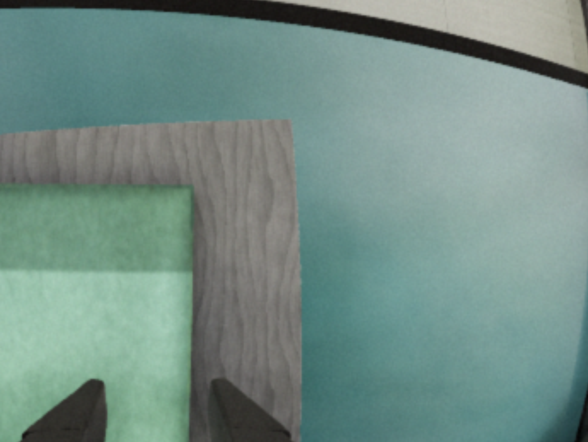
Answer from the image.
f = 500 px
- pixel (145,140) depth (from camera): 13.6 cm
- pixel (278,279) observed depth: 15.0 cm
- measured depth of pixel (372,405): 27.4 cm
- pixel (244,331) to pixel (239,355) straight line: 0.8 cm
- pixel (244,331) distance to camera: 14.7 cm
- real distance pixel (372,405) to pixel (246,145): 19.0 cm
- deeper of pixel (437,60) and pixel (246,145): pixel (437,60)
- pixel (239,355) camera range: 14.7 cm
